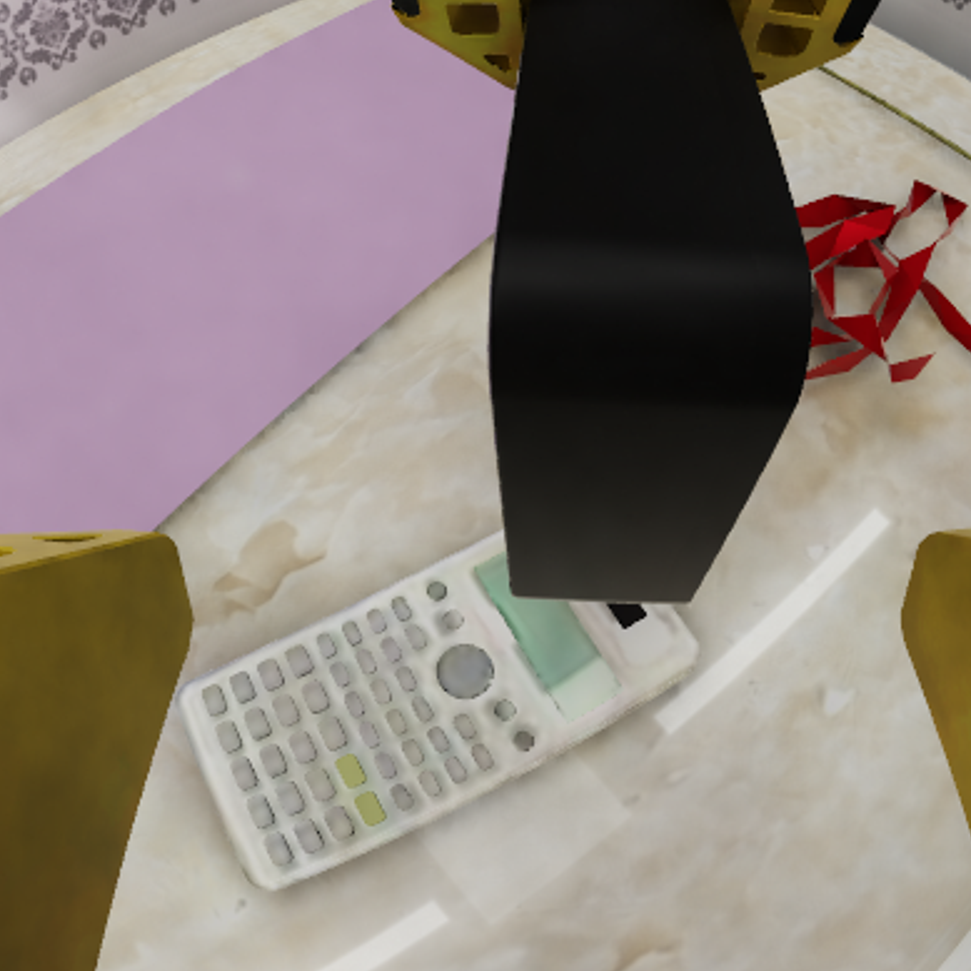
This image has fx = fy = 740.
Looking at the spot at <617, 852> and the red ribbon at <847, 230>, the one closer to the robot's fingers is the spot at <617, 852>.
The sideways and vertical offset from the gripper's axis to the black box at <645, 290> is 11 mm right and 30 mm up.
The horizontal and vertical correction to target the spot at <615, 615> is 26 mm right and 101 mm down.
The axial distance from the jaws to the spot at <615, 615> is 140 mm.
Moving straight along its axis, the tool tip reaches the level of the black box after 21 mm.
